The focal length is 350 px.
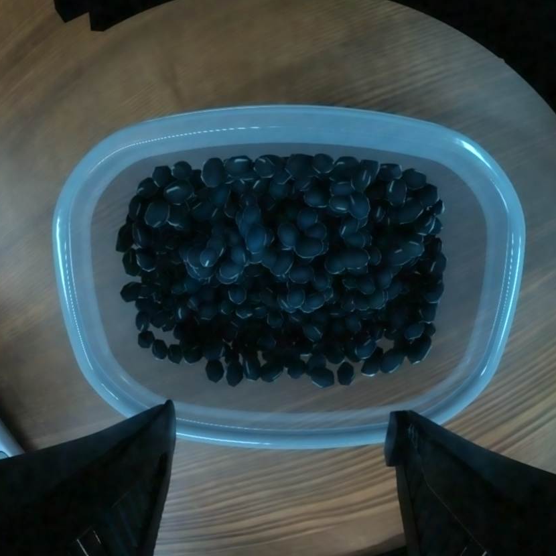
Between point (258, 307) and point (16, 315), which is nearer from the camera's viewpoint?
point (258, 307)

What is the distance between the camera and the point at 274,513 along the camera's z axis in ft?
0.821

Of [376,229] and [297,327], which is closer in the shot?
[376,229]

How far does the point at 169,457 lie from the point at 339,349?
9.1 centimetres

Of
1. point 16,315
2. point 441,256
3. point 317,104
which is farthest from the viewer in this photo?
point 16,315

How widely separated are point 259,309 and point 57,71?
0.580 feet

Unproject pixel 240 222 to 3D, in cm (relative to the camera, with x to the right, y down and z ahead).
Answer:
(-1.5, -2.2, 13.8)

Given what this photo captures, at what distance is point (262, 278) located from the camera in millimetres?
165

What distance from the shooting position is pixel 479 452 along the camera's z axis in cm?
5.4

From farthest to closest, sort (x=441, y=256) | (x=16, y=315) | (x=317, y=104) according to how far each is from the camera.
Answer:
(x=16, y=315), (x=317, y=104), (x=441, y=256)

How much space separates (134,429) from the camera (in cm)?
6.8

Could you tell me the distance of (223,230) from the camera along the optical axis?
5.72 inches

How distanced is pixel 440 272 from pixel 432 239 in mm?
15

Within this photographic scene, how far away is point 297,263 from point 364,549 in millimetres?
311

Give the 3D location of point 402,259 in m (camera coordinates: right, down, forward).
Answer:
(0.051, -0.007, 0.139)

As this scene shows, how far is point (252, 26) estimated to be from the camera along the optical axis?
14.3 cm

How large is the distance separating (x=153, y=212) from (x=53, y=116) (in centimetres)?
11.2

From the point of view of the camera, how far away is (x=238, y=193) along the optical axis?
0.497 feet

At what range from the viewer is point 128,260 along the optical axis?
5.24 inches

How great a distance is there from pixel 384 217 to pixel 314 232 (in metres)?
0.036

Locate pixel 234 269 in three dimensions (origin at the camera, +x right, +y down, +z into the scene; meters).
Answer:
(-0.017, -0.003, 0.140)

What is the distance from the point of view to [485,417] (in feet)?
0.703
